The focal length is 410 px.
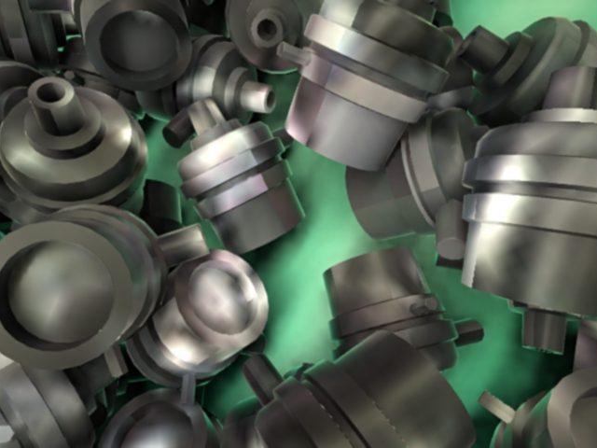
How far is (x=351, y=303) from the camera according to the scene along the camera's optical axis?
4.20 inches

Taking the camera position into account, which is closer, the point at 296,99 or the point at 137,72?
the point at 296,99

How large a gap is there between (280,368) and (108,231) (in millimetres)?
78

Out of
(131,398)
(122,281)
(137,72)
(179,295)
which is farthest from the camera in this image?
(131,398)

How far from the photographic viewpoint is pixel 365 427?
0.222 ft

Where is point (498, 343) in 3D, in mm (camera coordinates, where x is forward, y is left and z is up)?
(123, -59, -36)

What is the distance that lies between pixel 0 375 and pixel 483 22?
0.172 metres

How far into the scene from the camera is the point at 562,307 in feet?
0.234

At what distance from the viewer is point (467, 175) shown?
0.085m

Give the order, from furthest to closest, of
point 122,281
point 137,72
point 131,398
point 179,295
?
1. point 131,398
2. point 137,72
3. point 179,295
4. point 122,281

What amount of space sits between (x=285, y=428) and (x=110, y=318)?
0.037 m

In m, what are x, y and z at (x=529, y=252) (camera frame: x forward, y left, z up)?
(0.073, -0.040, -0.005)

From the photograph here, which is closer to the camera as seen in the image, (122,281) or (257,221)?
(122,281)

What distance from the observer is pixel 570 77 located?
8.0 centimetres

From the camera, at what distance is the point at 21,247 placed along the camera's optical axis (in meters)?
0.071

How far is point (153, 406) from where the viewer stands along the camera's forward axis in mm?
107

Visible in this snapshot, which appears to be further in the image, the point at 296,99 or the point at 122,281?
the point at 296,99

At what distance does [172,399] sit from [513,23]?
15.8cm

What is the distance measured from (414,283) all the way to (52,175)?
0.296ft

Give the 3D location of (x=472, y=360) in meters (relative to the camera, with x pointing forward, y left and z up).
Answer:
(0.124, -0.052, -0.041)

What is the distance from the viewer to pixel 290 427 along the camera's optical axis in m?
0.070

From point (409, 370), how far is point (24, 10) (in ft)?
0.458

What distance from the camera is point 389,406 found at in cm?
7.1
